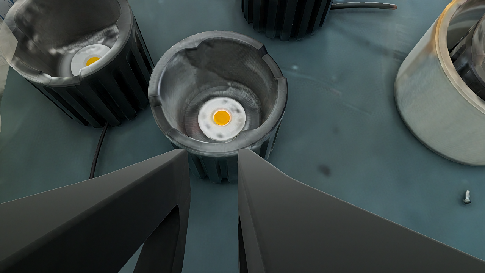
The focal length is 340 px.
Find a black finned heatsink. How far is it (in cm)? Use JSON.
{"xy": [194, 113], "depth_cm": 18.2}
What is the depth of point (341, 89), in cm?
21.2
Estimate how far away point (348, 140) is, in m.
0.200
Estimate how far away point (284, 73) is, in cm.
21.6
